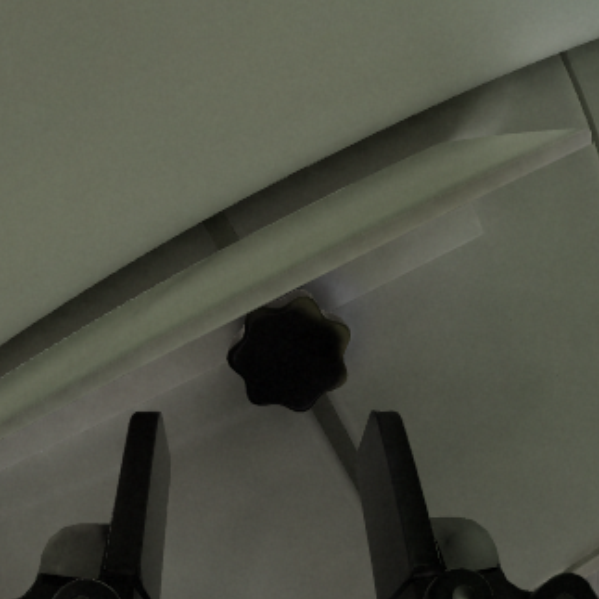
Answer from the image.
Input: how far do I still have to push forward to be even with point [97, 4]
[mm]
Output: 56
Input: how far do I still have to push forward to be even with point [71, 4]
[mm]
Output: 56
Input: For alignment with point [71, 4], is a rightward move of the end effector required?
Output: No
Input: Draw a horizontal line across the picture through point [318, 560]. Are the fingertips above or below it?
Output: Above
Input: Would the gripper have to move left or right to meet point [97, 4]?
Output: left
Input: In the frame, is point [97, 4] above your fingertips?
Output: Yes
